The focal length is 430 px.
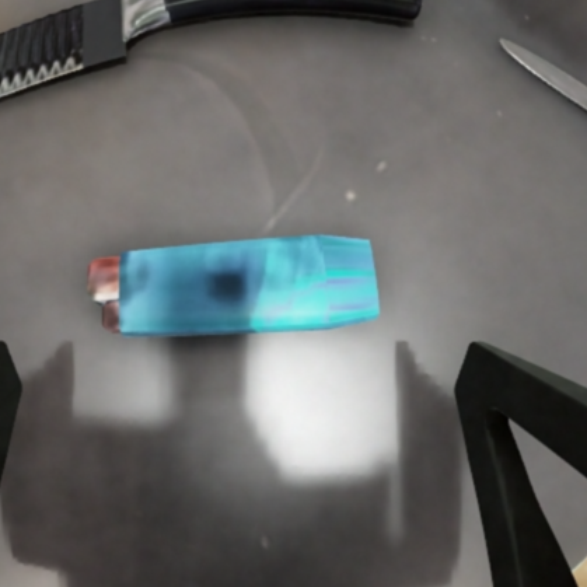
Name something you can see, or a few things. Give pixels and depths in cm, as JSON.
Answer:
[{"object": "blue lighter", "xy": [209, 279], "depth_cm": 11.9}]

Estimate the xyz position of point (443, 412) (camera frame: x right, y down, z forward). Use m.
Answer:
(0.048, 0.037, 0.130)

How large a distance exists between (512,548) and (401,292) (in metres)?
0.086

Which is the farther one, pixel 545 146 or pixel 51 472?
pixel 545 146

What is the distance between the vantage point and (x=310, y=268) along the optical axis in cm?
12.2

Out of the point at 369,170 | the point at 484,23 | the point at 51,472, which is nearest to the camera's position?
the point at 51,472

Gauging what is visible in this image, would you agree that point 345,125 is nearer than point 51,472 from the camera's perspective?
No

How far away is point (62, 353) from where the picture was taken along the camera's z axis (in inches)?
4.82

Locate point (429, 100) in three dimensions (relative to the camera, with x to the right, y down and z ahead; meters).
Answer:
(0.054, -0.075, 0.152)

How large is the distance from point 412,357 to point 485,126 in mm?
96

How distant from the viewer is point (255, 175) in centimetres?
13.9

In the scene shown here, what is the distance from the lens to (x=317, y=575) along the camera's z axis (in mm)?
116

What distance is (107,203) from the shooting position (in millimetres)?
133

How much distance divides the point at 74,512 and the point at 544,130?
0.748ft

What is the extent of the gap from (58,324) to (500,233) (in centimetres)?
15.4

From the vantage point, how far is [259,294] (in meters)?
0.119

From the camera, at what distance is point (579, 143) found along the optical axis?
15.7 centimetres

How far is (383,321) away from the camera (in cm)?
13.4
